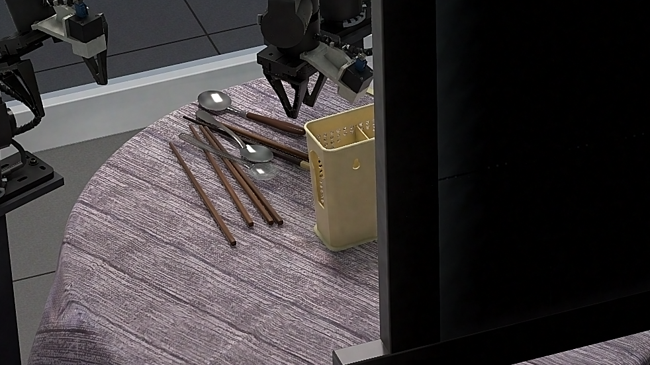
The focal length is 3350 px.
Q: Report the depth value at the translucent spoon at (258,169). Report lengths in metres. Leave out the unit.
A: 4.37
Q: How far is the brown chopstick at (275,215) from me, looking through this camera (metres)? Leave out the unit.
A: 4.28
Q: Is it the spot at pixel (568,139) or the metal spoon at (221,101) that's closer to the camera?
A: spot at pixel (568,139)
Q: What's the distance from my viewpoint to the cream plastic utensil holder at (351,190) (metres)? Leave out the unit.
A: 4.18
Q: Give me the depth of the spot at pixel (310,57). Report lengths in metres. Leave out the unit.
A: 4.31
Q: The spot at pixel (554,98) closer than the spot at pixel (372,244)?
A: Yes.
